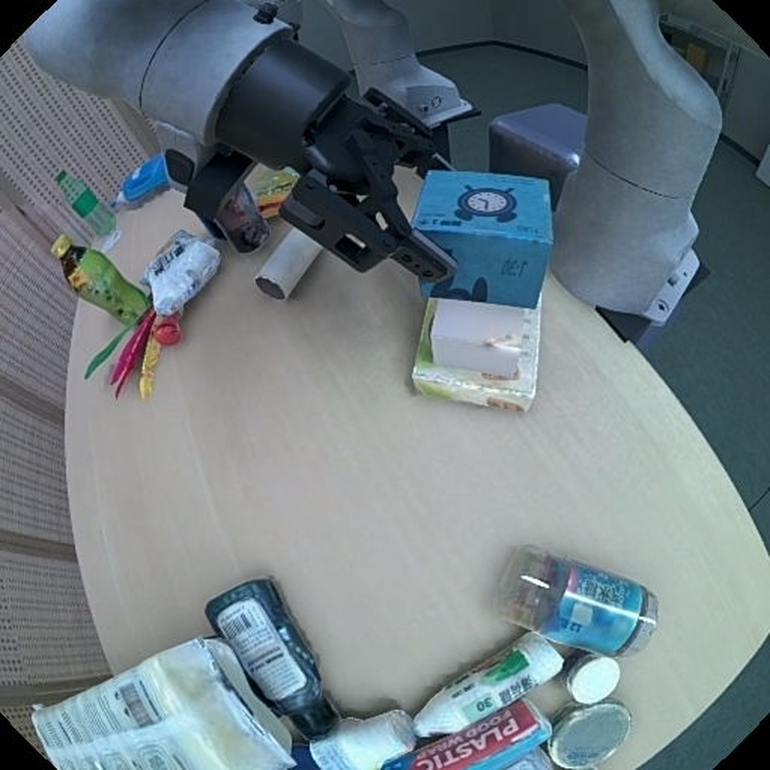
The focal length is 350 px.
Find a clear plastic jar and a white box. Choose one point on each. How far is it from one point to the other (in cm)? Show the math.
Clear plastic jar: at (548, 587), depth: about 17.1 cm
White box: at (472, 340), depth: about 22.4 cm
Difference in the image plane: about 15.8 cm
Depth difference = 22.4 - 17.1 = 5.3 cm
Straight-line distance = sqrt(difference in the image plane^2 + depth difference^2) = sqrt(15.8^2 + 5.3^2) = 16.7 cm
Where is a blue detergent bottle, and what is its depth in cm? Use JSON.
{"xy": [149, 172], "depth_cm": 61.0}
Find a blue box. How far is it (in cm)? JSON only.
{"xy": [501, 226], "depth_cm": 17.7}
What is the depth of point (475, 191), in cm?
19.4
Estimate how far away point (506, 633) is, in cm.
20.6
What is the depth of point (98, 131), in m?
0.612
